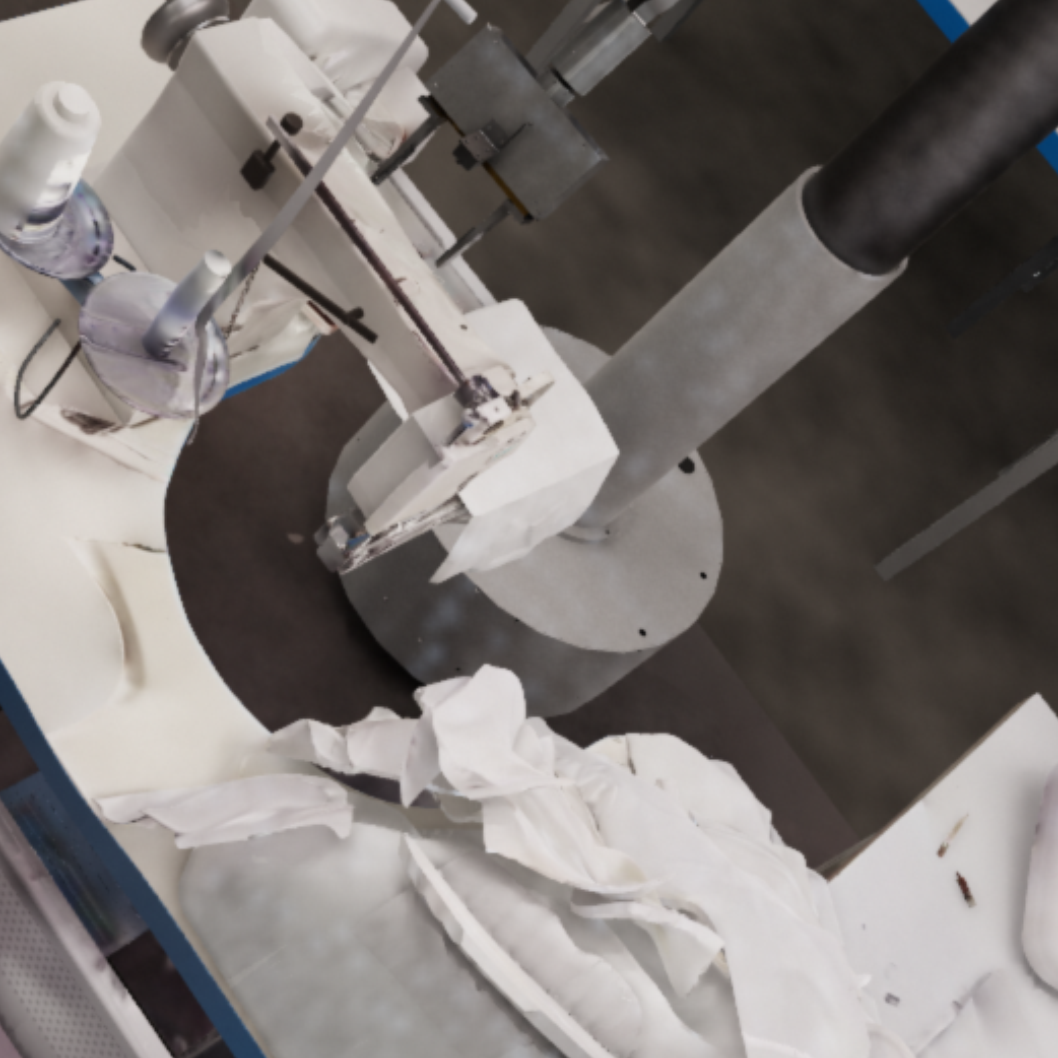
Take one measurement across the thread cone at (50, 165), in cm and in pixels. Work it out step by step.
Physical size: about 6.1 cm
Edge pixels: (0, 140), (78, 179)
Size in the image = sqrt((78 - 0)^2 + (179 - 140)^2) = 87 px
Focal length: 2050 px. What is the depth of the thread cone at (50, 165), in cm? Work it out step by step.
Depth = focal length * physical size / size in the image = 2050 * 6.1 / 87 = 143.7 cm
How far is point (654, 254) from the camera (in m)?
3.53
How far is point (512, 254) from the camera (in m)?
3.35
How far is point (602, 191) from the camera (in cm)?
354.3
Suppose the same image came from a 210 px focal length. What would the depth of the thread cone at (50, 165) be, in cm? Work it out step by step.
Depth = focal length * physical size / size in the image = 210 * 6.1 / 87 = 14.7 cm
